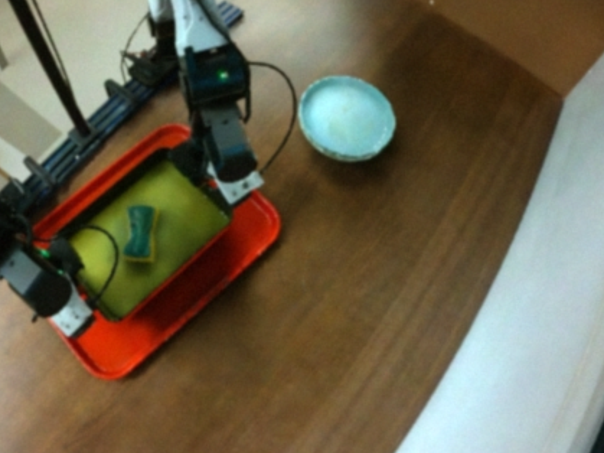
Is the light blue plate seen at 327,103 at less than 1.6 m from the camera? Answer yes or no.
Yes.
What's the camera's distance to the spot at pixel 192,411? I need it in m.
0.667
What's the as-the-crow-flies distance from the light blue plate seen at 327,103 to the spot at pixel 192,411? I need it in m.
0.609
